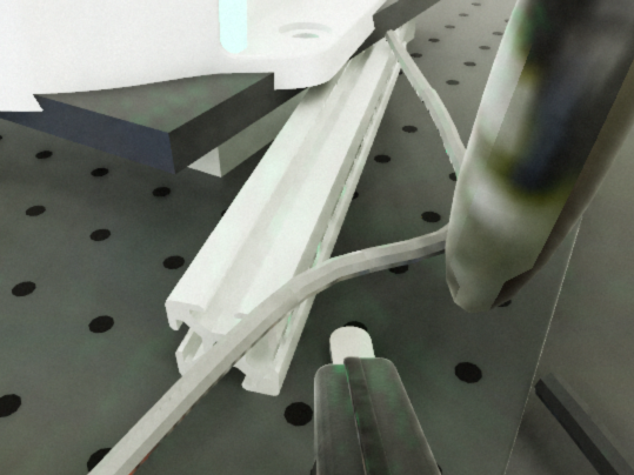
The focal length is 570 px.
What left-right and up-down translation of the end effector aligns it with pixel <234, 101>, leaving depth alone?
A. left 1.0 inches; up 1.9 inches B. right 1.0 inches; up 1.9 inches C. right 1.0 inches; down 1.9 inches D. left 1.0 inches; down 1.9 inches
A
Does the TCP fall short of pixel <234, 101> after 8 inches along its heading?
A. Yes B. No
B
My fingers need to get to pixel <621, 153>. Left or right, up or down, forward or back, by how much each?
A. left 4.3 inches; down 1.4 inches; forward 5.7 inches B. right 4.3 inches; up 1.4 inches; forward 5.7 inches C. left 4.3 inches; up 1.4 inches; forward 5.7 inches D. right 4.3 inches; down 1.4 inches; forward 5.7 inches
B
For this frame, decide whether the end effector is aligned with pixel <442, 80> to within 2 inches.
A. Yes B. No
B
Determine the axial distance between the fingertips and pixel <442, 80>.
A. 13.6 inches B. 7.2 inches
B
